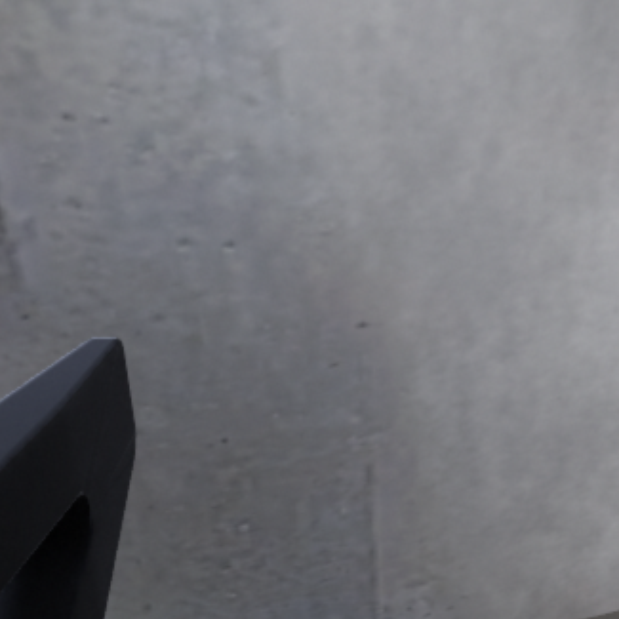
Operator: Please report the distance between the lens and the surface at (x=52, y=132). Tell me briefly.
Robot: Approximately 0.780 m.
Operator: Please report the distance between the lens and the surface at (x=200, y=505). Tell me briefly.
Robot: Approximately 1.052 m.
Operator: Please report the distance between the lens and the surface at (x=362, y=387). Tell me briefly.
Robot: Approximately 0.994 m.
